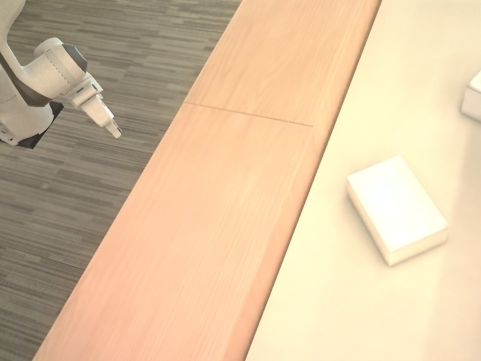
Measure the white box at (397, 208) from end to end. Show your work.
Actual size ≈ 26.1 cm
Edge pixels: (373, 165), (422, 252)
Size in the image = sqrt((422 - 373)^2 + (252 - 165)^2) = 100 px
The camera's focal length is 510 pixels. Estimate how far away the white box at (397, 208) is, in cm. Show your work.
Distance = focal length * actual size / size in the image = 510 * 26.1 / 100 = 133.1 cm
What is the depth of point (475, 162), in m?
1.44
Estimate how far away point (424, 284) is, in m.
1.26
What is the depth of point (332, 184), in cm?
146.2
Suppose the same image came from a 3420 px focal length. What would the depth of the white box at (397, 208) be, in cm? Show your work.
Distance = focal length * actual size / size in the image = 3420 * 26.1 / 100 = 892.6 cm
